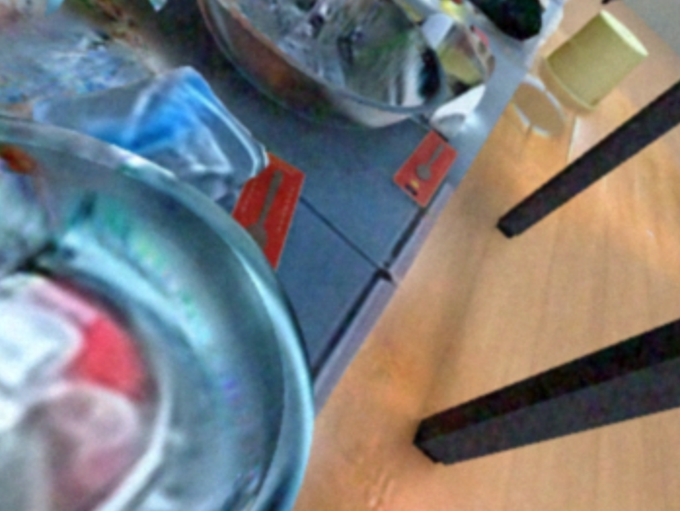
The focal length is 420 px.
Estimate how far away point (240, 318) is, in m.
0.22
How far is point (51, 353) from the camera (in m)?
0.20
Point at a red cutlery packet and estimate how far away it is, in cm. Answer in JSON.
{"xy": [433, 158], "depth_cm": 47.6}
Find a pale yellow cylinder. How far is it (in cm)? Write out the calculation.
Location: (606, 45)
Endpoints: (575, 34), (620, 81)
Size in pixels = √((620 − 575)² + (81 − 34)²) = 65 px
Physical size ≈ 24.6 cm
Distance from the camera = focal length × physical size ÷ size in pixels = 420 × 24.6 ÷ 65 = 159.0 cm
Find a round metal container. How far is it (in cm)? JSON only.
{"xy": [328, 63], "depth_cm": 47.3}
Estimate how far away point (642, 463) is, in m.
0.70
